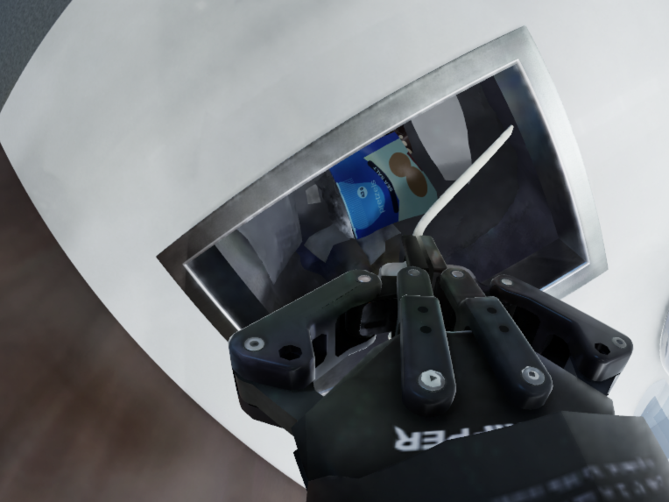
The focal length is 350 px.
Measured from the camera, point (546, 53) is 16 cm away.
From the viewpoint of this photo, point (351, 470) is 6 cm away.
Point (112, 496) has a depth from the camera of 17 cm.
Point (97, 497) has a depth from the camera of 16 cm.
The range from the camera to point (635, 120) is 16 cm.
